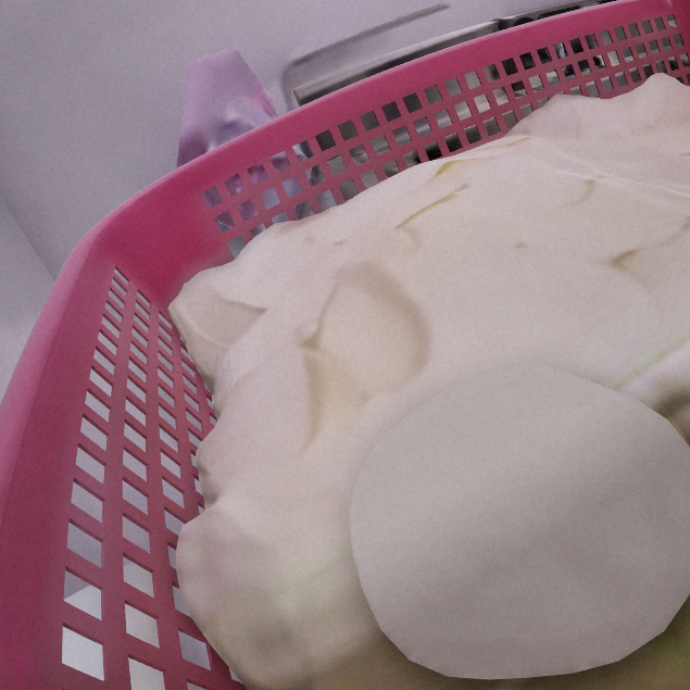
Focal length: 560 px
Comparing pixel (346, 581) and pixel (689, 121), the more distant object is pixel (689, 121).
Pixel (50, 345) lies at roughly 12.0 cm from the camera.
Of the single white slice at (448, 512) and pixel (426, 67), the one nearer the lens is the single white slice at (448, 512).
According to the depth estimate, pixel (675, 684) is 5.7 cm from the camera.
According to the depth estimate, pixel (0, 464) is 8.2 cm from the camera.
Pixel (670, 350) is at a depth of 9.6 cm.
